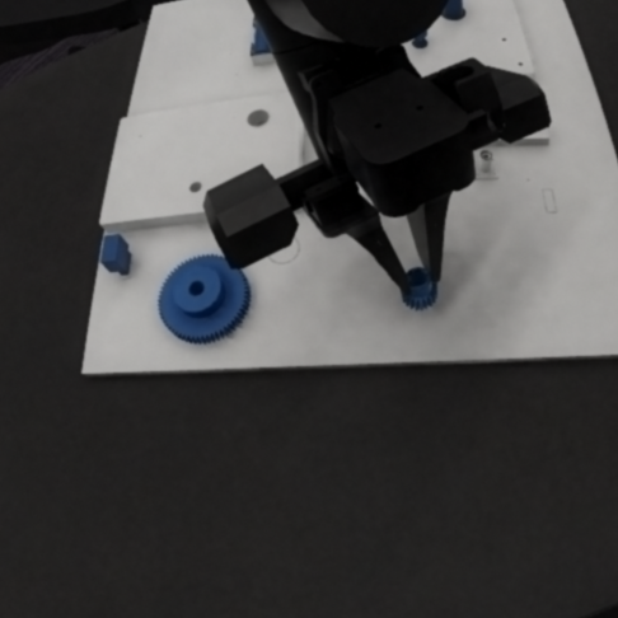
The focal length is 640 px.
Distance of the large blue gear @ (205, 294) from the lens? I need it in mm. 405
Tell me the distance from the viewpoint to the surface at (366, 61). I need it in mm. 277
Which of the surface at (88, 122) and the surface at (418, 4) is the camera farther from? surface at (88, 122)
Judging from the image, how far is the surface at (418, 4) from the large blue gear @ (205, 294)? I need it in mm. 249
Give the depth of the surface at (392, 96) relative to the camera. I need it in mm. 267
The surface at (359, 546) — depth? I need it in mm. 353
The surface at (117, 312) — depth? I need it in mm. 436
